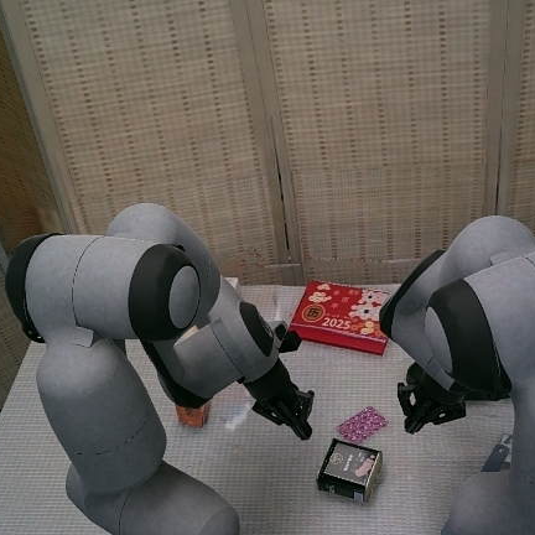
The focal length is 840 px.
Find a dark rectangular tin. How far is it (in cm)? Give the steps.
Location: (348, 468)
Edges: (321, 463), (376, 478)
Span in pixels = √((376 - 321)² + (478 - 463)²) = 57 px
Actual span ≈ 10.0 cm
Depth = focal length × actual span / span in pixels = 840 × 10.0 / 57 = 147.4 cm
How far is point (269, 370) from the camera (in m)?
1.379
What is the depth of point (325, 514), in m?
1.460
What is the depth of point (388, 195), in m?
1.987
